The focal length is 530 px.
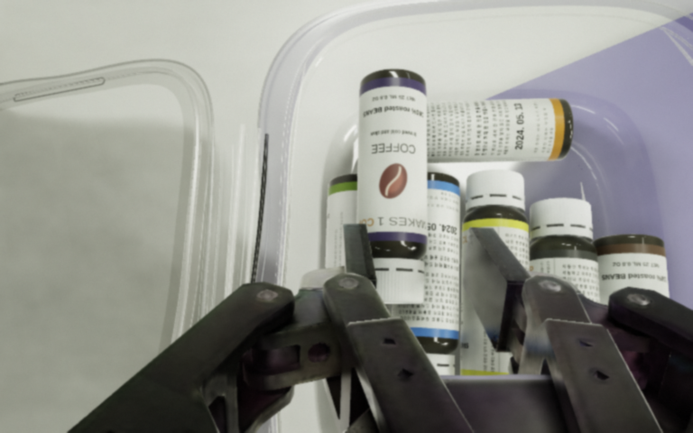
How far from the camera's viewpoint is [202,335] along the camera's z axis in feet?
0.33

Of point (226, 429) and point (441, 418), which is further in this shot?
point (226, 429)

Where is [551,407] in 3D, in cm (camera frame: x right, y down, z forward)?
(3.5, 3.2, 9.0)

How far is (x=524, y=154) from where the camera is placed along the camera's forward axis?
0.655 feet

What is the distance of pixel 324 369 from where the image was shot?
12.2cm

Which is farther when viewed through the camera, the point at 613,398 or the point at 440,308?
the point at 440,308

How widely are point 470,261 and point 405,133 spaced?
0.05 metres

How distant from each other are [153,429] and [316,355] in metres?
0.05

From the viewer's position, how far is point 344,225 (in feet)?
0.53

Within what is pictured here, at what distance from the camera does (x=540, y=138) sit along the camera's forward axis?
195mm

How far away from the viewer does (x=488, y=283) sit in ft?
0.48

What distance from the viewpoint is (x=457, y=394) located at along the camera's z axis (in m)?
0.09

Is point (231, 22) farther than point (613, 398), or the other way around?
point (231, 22)

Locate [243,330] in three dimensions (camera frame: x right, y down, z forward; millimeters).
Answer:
(-20, 22, 103)

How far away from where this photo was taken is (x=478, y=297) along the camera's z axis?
6.17 inches

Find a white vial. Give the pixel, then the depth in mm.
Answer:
(401, 124), 174 mm

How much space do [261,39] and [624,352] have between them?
0.20m

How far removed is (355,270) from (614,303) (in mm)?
60
